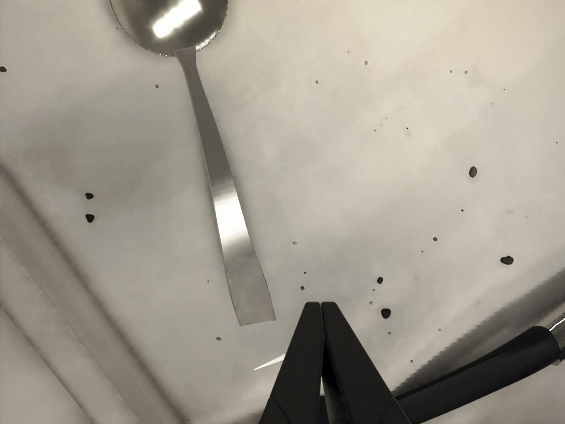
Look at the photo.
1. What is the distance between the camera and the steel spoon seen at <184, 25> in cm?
16.3 centimeters.
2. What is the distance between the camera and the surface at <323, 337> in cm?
11.4 centimeters.
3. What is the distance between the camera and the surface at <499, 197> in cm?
20.5 centimeters.
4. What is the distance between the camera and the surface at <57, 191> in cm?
16.3 centimeters.
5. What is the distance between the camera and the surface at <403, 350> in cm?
20.2 centimeters.
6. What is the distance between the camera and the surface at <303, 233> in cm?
18.6 centimeters.
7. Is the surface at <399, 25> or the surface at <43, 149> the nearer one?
The surface at <43, 149>.
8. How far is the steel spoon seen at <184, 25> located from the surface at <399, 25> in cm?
8.5 centimeters.
